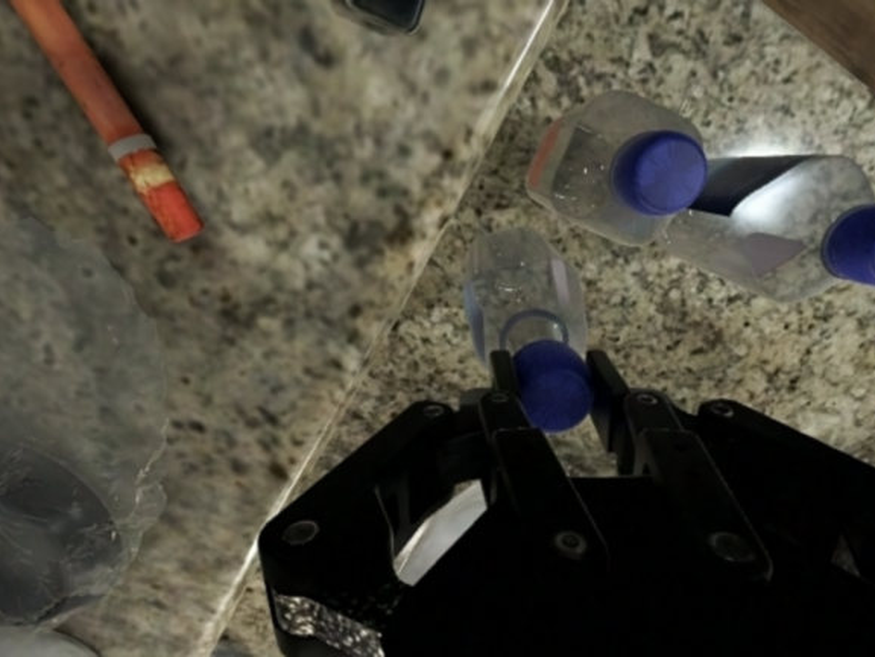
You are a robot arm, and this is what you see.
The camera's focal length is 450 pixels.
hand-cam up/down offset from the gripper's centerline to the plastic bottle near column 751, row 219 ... 5.2 cm up
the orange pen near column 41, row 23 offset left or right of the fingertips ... 20.7 cm to the left
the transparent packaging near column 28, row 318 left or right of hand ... Left
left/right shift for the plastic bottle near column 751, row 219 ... 10.5 cm to the right
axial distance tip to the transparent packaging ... 5.1 cm
